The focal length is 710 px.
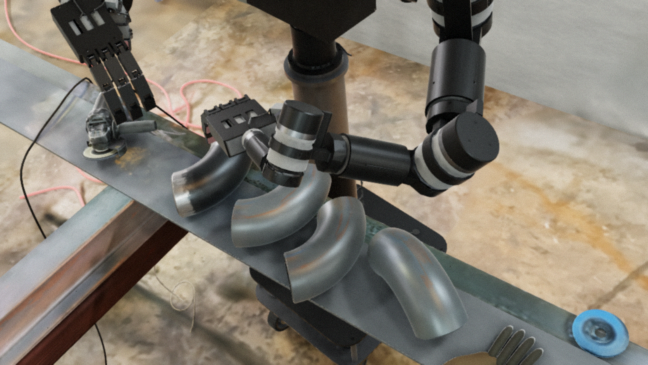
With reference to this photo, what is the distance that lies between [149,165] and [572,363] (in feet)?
3.728

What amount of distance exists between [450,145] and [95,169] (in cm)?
106.6

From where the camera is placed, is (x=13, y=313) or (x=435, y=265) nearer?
(x=435, y=265)

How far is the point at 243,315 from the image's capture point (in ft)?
9.701

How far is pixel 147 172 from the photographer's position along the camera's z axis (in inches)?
72.93

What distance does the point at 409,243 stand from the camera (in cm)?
145.5

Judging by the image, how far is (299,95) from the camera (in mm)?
1935

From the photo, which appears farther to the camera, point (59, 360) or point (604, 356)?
point (59, 360)

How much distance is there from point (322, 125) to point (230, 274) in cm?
203.2

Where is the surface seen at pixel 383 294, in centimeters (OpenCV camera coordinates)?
(12.8, 24.2, 153.5)

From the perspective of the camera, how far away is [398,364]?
9.018 feet

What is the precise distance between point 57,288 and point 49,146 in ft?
1.375

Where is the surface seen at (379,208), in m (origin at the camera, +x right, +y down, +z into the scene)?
(0.216, 0.100, 2.761)

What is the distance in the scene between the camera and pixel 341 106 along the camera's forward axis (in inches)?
77.76

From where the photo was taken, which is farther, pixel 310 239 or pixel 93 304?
pixel 93 304

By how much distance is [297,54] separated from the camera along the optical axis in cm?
185.5

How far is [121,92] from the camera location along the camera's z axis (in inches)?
61.35
